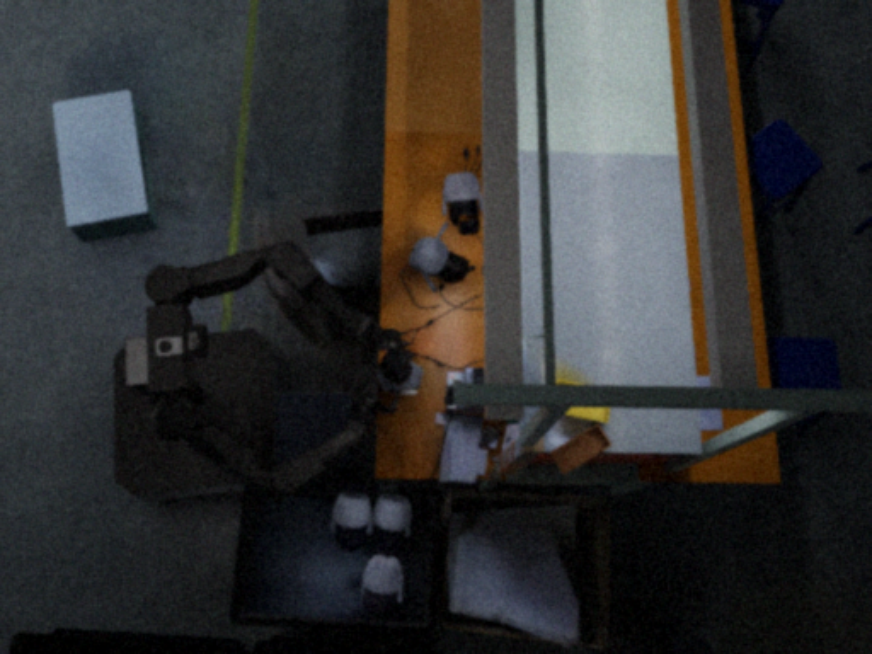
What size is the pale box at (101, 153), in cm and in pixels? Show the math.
True span: about 62.4 cm
Endpoints: (93, 95), (114, 236)
Span in the image = sqrt((114 - 93)^2 + (236 - 95)^2) = 143 px
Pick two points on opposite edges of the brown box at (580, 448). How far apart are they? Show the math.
True span: about 15.9 cm
Endpoints: (556, 463), (605, 434)
Span in the image = sqrt((605 - 556)^2 + (463 - 434)^2) = 57 px
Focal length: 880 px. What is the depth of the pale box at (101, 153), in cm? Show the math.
Distance = focal length * true span / span in the image = 880 * 62.4 / 143 = 384.0 cm
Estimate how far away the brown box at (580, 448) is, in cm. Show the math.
Distance = focal length * true span / span in the image = 880 * 15.9 / 57 = 245.5 cm
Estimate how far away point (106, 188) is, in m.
3.704
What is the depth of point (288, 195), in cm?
392.7
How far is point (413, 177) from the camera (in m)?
3.154
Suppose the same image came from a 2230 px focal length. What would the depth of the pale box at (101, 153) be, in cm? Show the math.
Distance = focal length * true span / span in the image = 2230 * 62.4 / 143 = 973.1 cm
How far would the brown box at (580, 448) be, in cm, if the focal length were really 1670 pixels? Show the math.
Distance = focal length * true span / span in the image = 1670 * 15.9 / 57 = 465.8 cm
